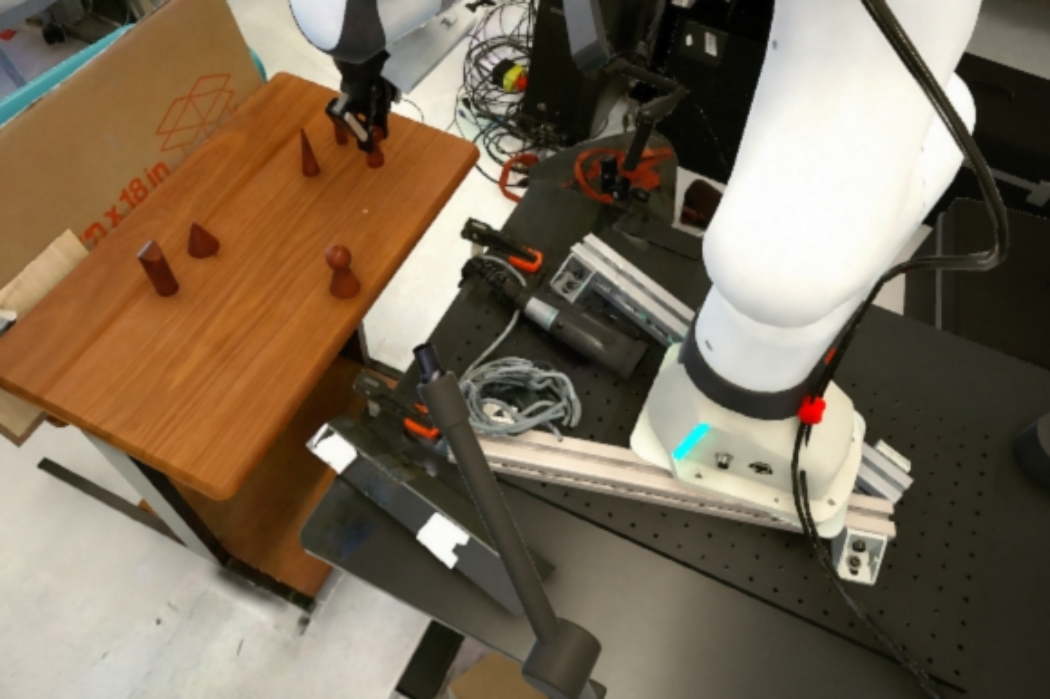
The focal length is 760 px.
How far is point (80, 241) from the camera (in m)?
0.958
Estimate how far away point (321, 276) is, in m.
0.950
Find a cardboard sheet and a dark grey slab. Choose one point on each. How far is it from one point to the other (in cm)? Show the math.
Cardboard sheet: pixel (124, 114), depth ≈ 96.8 cm
Dark grey slab: pixel (393, 493), depth ≈ 79.6 cm
Offset across the image ≈ 57.9 cm
Depth offset = 96.8 - 79.6 = 17.2 cm
Straight-line distance = sqrt(offset across the image^2 + depth offset^2) = sqrt(57.9^2 + 17.2^2) = 60.4 cm
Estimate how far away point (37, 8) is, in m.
1.764
